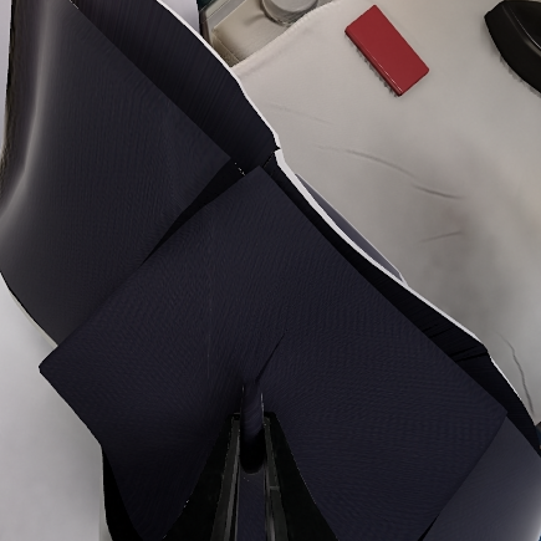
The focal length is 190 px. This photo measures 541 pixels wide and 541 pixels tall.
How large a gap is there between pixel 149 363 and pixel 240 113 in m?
0.150

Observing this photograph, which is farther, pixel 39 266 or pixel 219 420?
pixel 39 266

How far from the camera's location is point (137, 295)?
0.099m

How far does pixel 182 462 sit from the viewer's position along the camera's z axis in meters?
0.094

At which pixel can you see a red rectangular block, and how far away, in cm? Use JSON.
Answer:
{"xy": [381, 40], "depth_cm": 35.7}

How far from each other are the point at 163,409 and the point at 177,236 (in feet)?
0.304

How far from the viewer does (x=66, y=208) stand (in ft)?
0.332

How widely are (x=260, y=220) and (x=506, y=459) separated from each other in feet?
0.640

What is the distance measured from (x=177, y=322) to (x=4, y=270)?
6.13 inches

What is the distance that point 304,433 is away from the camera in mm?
93

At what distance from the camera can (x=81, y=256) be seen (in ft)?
0.343

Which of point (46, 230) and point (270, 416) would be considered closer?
point (270, 416)

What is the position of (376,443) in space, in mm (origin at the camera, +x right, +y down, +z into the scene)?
(49, 82, 96)

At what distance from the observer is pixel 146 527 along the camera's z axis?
0.089 m

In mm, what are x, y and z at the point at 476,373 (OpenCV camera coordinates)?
(141, 72, 149)

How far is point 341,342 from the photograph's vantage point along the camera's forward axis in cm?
10.6

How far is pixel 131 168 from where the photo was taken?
0.089 m
